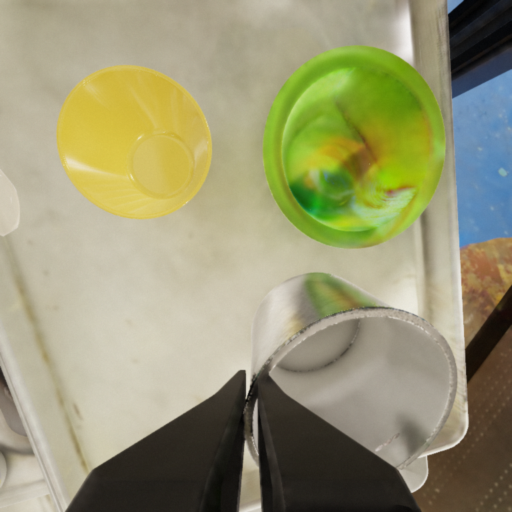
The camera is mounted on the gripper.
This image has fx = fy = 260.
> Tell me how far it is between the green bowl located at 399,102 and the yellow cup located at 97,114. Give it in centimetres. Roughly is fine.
Roughly 22cm.
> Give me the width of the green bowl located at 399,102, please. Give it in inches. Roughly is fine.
Roughly 5in.
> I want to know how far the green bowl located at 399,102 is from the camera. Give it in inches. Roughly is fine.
Roughly 8in.
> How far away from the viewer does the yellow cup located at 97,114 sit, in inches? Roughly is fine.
Roughly 7in.
